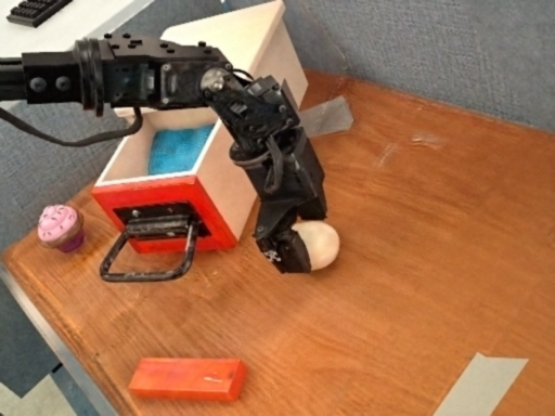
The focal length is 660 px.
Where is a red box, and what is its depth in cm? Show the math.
Location: (146, 375)
Opposite edges: (187, 358), (187, 399)
Span in pixels = 399 - 358 = 41 px
Real span ≈ 3.1 cm
Distance = focal length · real span / span in pixels = 660 · 3.1 / 41 = 49.9 cm
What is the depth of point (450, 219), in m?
0.526
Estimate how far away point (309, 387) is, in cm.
46.8
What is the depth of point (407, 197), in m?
0.563
